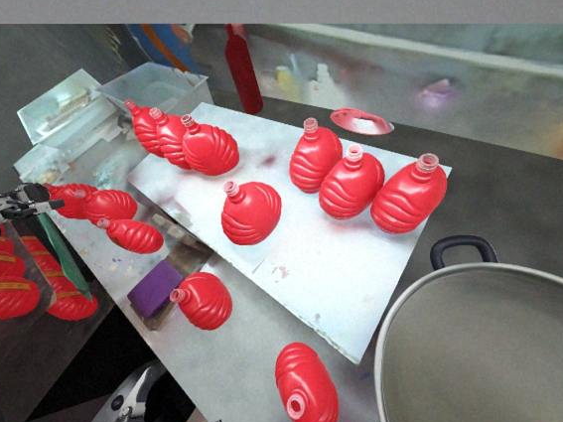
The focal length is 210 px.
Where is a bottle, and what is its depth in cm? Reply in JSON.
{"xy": [414, 196], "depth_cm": 29.6}
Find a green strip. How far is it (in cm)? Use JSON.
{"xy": [73, 271], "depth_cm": 67.2}
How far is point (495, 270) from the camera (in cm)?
27.6
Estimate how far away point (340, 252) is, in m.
0.402
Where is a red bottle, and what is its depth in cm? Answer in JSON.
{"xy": [234, 61], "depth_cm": 68.6}
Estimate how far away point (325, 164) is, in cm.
39.5
